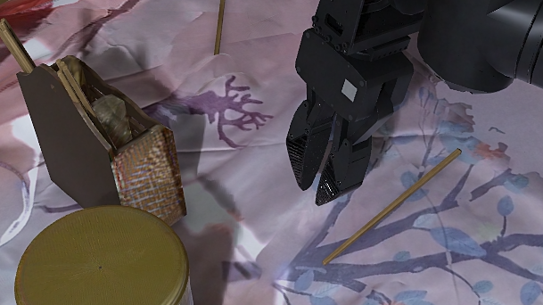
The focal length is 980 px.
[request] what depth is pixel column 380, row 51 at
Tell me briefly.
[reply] Roughly 76 cm.
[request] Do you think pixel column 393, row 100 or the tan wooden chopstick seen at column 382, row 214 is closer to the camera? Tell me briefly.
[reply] Pixel column 393, row 100 sits closer.
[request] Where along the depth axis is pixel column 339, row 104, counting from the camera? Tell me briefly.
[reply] That's 79 cm.
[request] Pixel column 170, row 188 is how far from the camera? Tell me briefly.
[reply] 96 cm, roughly.
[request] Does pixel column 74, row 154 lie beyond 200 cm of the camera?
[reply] nope
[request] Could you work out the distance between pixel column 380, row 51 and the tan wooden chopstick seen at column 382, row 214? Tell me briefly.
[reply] Around 26 cm.
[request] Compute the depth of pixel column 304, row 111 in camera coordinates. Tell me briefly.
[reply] It's about 85 cm away.
